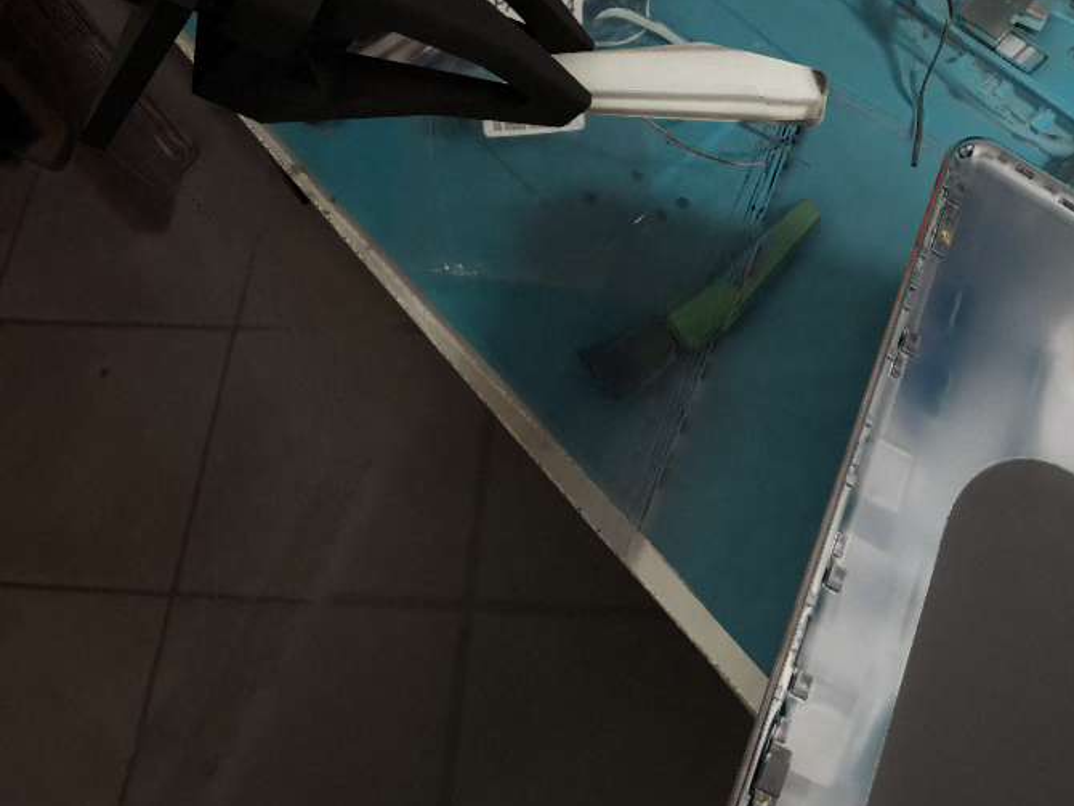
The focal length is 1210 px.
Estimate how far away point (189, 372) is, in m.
1.458
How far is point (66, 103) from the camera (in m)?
1.686
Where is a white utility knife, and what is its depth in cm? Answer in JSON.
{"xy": [759, 98], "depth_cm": 29.2}
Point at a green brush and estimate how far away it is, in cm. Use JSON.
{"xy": [725, 306], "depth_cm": 44.0}
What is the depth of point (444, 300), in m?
0.462
